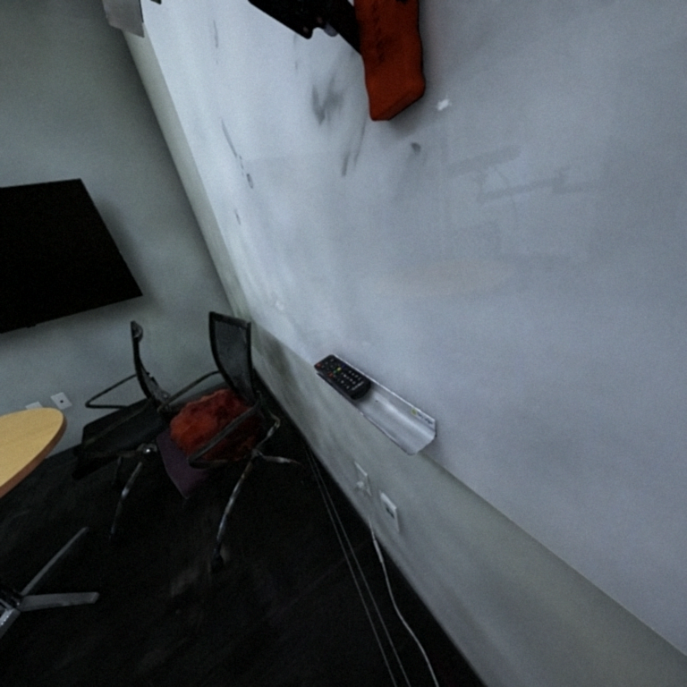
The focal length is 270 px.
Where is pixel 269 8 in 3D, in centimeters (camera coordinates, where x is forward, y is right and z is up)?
(23.5, -6.4, 28.9)

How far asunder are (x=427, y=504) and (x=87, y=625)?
59.66 inches

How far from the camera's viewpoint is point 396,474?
67.7 cm

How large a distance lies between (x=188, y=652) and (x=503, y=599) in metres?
1.140

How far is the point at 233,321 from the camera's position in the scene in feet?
4.043

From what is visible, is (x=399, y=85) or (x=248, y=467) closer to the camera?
(x=399, y=85)

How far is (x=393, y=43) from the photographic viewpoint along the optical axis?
219 millimetres

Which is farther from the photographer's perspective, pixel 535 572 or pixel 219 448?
pixel 219 448

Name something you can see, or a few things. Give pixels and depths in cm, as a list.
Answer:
- black remote control [349, 377]: 55.2 cm
- metal marker tray [401, 423]: 45.4 cm
- orange eraser [388, 21]: 21.6 cm
- chair [139, 429]: 143.0 cm

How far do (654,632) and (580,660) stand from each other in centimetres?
18.4

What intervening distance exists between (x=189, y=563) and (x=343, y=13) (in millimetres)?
1754

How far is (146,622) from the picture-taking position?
3.481 feet

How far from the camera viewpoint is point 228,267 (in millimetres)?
1663

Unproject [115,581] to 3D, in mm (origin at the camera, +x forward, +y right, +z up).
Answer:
(1218, -1015, -1063)

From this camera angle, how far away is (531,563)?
0.386m

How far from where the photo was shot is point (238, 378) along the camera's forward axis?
1297 mm

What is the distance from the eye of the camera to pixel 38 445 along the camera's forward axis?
3.252 ft

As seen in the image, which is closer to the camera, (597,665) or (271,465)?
(597,665)
